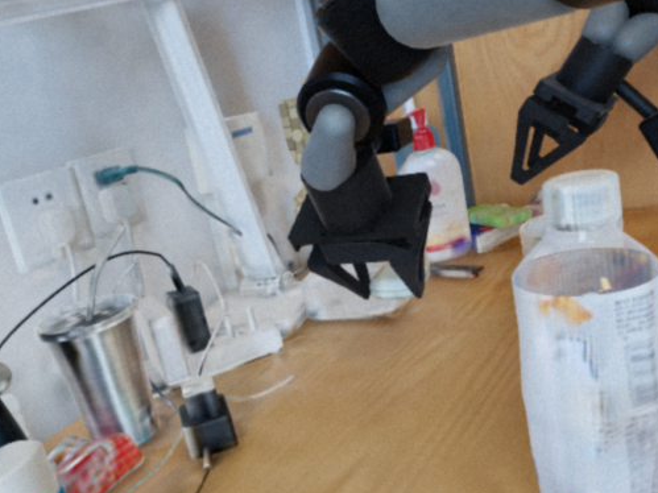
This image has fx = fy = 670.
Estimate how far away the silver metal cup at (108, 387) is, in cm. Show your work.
Real size ≈ 6.5 cm
Edges: (73, 400), (147, 375)
Size in the image = √((147 − 73)² + (400 − 375)²) = 78 px
Depth = focal length × real size ÷ size in the image = 670 × 6.5 ÷ 78 = 55.8 cm
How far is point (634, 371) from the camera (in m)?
0.27
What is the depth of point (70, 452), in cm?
54.2
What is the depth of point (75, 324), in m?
0.56
